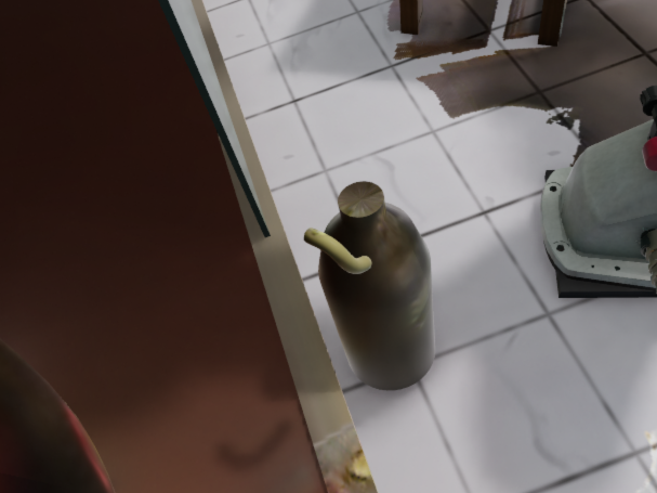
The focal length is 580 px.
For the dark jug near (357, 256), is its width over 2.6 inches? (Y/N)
Y
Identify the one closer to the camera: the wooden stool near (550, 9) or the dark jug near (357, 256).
the dark jug
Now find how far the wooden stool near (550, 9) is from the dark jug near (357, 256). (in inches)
roughly 21.9 inches
